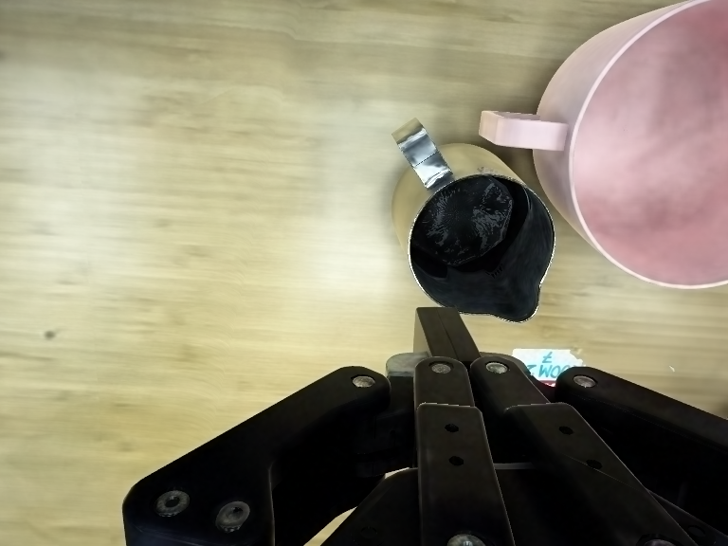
nearest to cam (the surface at column 12, row 198|the surface at column 606, row 57)	surface at column 606, row 57
greater camera distance (the surface at column 556, row 321, the surface at column 226, row 2)	surface at column 556, row 321
the silver container near column 458, row 190 distance to camera (mm)	324
depth separation the surface at column 403, row 208 to the surface at column 309, row 274 (mm)	65
